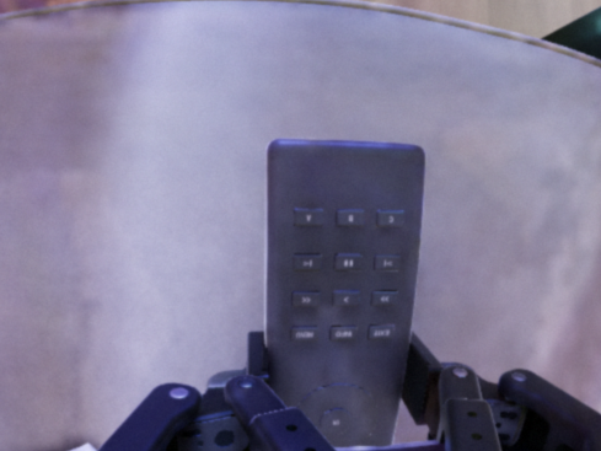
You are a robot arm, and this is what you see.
[request] hey which is further back, pixel <223, 141> or pixel <300, 358>
[reply] pixel <223, 141>
[request] hey which is further back, pixel <381, 385> or pixel <97, 433>
[reply] pixel <97, 433>
[request] hey which is further back, pixel <196, 15> or pixel <350, 391>
[reply] pixel <196, 15>
